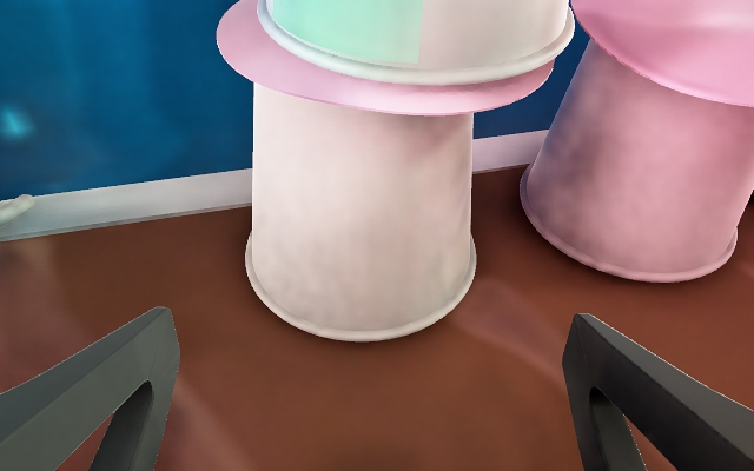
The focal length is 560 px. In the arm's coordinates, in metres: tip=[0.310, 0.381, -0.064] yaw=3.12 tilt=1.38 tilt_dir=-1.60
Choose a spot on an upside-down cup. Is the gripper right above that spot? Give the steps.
Upside-down cup: at (346, 180)
Where the gripper would land: (369, 407)
Error right in the image ≈ -0.007 m
Error up in the image ≈ 0.027 m
Image right, in the arm's axes = (cos(yaw), sin(yaw)) = (cos(3.12), sin(3.12)) = (-1.000, 0.022)
Image up, in the arm's axes = (-sin(yaw), cos(yaw)) = (-0.022, -1.000)
Move = error right * image right + error up * image up = -0.007 * (-1.000, 0.022) + 0.027 * (-0.022, -1.000) = (0.006, -0.027) m
Goal = tip + move = (0.310, 0.381) + (0.006, -0.027) = (0.316, 0.354) m
Distance to move = sqrt(0.006^2 + (-0.027)^2) = 0.028 m
Lined up (within 0.02 m)? 0.028 >= 0.02, so no
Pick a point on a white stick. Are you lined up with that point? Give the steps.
White stick: at (13, 205)
Where the gripper would land: (369, 407)
Error right in the image ≈ -0.113 m
Error up in the image ≈ 0.064 m
Image right, in the arm's axes = (cos(yaw), sin(yaw)) = (cos(3.12), sin(3.12)) = (-1.000, 0.022)
Image up, in the arm's axes = (-sin(yaw), cos(yaw)) = (-0.022, -1.000)
Move = error right * image right + error up * image up = -0.113 * (-1.000, 0.022) + 0.064 * (-0.022, -1.000) = (0.112, -0.066) m
Goal = tip + move = (0.310, 0.381) + (0.112, -0.066) = (0.422, 0.315) m
Distance to move = sqrt(0.112^2 + (-0.066)^2) = 0.130 m
Lined up (within 0.02 m)? 0.130 >= 0.02, so no
